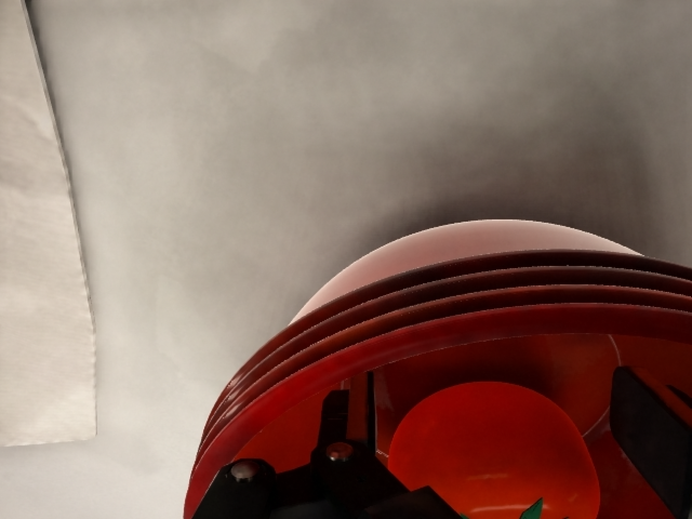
the surface at (x=14, y=241) distance to camera:
0.169 metres
3D dist the surface at (x=4, y=290) to the surface at (x=446, y=297):
0.146 metres
the surface at (x=14, y=241) → the surface at (x=463, y=356) length:
0.138 metres
3D dist the surface at (x=252, y=363) to the surface at (x=307, y=363):
0.021 metres
the surface at (x=252, y=363) distance to camera:
0.124 metres
farther of the surface at (x=318, y=43) and the surface at (x=446, y=297):
The surface at (x=318, y=43)
